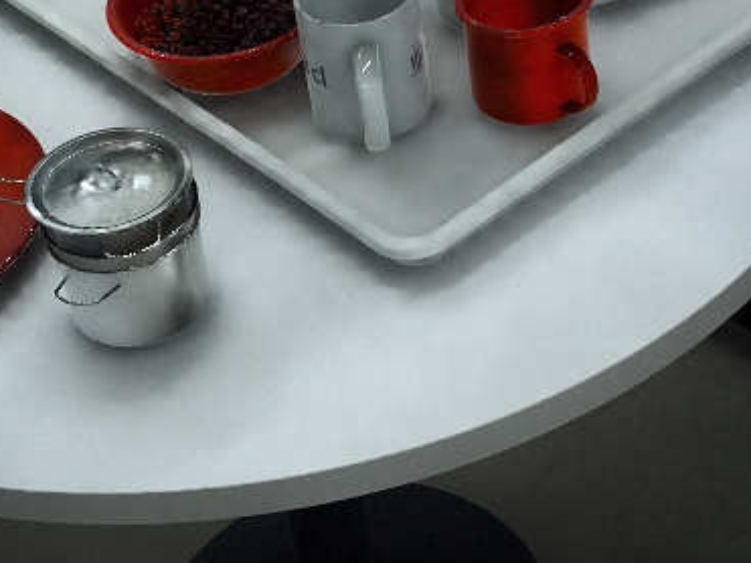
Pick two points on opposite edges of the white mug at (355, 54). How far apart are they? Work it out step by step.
Real span ≈ 8.0 cm
Endpoints: (303, 62), (424, 45)
Span in the image = √((424 − 303)² + (62 − 45)²) = 122 px
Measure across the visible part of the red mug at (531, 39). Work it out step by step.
Real span ≈ 8.0 cm
Endpoints: (465, 43), (589, 37)
Span in the image = √((589 − 465)² + (43 − 37)²) = 124 px
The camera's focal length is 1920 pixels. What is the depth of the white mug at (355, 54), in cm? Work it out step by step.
Depth = focal length × real span ÷ span in the image = 1920 × 8.0 ÷ 122 = 125.9 cm
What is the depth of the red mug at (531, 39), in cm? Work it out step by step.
Depth = focal length × real span ÷ span in the image = 1920 × 8.0 ÷ 124 = 123.9 cm
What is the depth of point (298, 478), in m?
1.069
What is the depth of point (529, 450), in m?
2.044
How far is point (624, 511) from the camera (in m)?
1.964
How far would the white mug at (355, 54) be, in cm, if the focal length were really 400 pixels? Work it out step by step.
Depth = focal length × real span ÷ span in the image = 400 × 8.0 ÷ 122 = 26.2 cm
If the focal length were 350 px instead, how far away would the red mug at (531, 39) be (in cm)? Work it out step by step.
Depth = focal length × real span ÷ span in the image = 350 × 8.0 ÷ 124 = 22.6 cm
